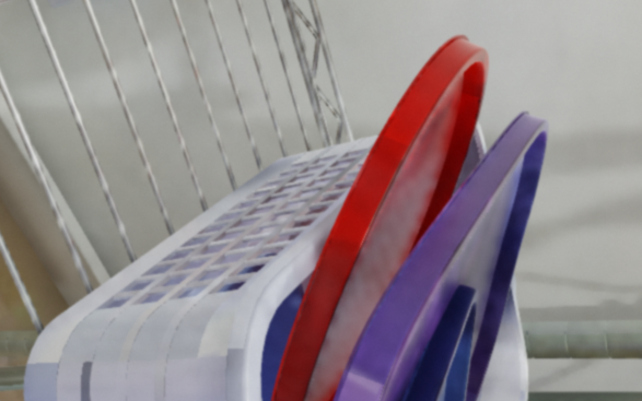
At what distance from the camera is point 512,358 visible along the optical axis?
1.630ft

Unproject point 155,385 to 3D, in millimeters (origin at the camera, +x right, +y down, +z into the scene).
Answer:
(-52, 58, 256)

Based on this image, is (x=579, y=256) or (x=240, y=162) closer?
(x=579, y=256)

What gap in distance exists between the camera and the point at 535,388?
42.12 inches

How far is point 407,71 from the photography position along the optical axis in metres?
0.862

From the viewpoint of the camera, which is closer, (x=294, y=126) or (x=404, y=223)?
(x=404, y=223)

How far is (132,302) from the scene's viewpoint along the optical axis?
0.976ft

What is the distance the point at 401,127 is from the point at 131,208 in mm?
888

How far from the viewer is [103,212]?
1.143 meters

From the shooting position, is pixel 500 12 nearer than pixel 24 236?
Yes

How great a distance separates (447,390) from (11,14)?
0.802 meters

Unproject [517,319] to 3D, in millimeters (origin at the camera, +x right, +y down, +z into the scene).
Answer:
(116, 71, 490)

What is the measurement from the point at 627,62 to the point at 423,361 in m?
0.563

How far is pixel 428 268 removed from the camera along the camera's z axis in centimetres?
25.9

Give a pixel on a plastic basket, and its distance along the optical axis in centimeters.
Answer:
[170,358], 25.6 centimeters

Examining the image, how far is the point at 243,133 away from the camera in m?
0.982

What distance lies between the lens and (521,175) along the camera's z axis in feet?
1.510

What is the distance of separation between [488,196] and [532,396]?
0.616 metres
